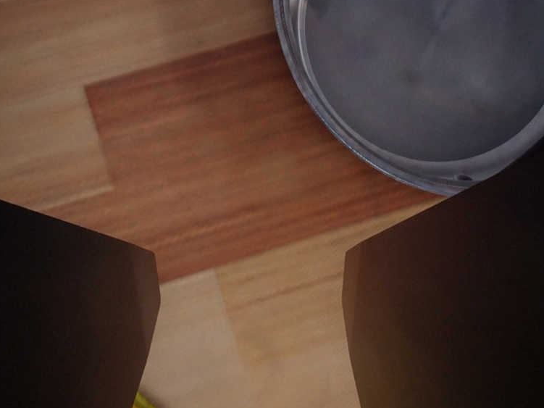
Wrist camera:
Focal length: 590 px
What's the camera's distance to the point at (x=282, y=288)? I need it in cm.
17cm

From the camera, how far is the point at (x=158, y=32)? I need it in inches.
7in

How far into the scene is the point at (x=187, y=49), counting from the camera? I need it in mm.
167mm

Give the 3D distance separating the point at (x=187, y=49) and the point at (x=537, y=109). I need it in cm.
10cm

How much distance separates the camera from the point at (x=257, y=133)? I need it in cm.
17cm

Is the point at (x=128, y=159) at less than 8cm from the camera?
no

